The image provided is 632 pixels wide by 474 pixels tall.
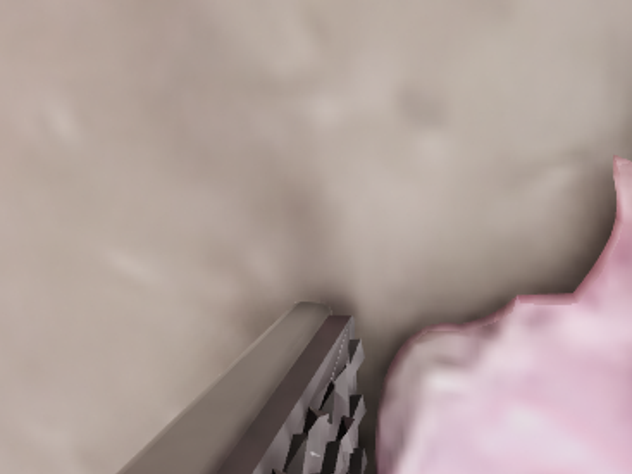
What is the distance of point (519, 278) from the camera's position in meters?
0.06

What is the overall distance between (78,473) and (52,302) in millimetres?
17

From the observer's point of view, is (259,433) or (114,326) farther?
(114,326)

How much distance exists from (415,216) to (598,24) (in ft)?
0.07

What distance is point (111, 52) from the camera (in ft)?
0.22

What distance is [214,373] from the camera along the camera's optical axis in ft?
0.24

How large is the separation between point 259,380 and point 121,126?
0.03 metres

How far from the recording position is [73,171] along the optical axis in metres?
0.07

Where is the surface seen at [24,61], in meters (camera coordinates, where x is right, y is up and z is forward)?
(-0.021, 0.013, 0.070)

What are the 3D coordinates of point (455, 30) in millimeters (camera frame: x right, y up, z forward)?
(11, 16, 60)

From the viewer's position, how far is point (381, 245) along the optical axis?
0.07 meters

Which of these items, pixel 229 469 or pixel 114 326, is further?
pixel 114 326

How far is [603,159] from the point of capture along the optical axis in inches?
2.31

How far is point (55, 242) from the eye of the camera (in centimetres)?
7.3

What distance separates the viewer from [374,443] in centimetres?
7.1

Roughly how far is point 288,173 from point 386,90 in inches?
0.42
